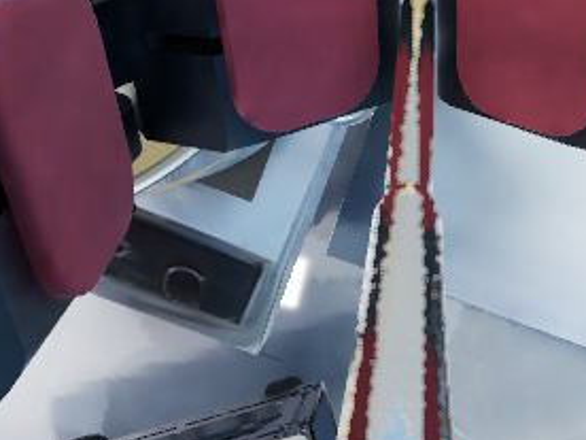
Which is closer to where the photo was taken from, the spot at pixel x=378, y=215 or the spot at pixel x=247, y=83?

the spot at pixel x=378, y=215

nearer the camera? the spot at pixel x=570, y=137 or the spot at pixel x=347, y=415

the spot at pixel x=347, y=415

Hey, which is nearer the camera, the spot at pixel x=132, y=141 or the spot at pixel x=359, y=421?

the spot at pixel x=359, y=421

